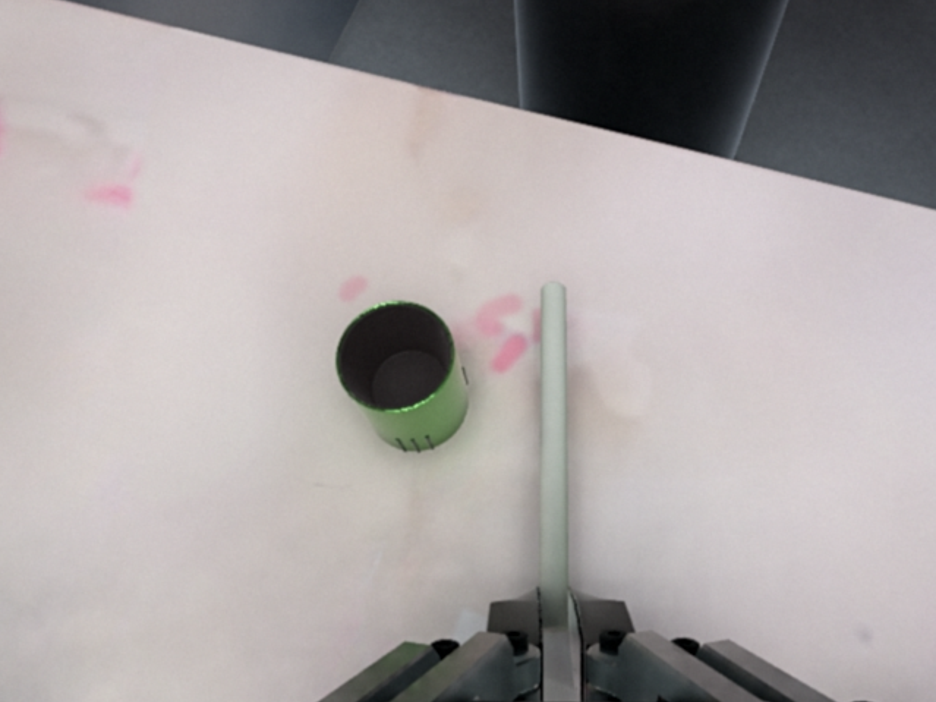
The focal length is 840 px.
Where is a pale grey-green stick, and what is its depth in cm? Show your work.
Position in the image: (557, 299)
Opposite edges: (553, 281), (553, 632)
Span in pixels = 632 - 281 = 351 px
Real span ≈ 10.4 cm
Depth = focal length · real span / span in pixels = 840 · 10.4 / 351 = 24.9 cm
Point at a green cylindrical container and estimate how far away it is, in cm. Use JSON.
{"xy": [387, 356], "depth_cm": 27.7}
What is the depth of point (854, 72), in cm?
59.8
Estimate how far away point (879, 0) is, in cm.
62.2
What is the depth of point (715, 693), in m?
0.123
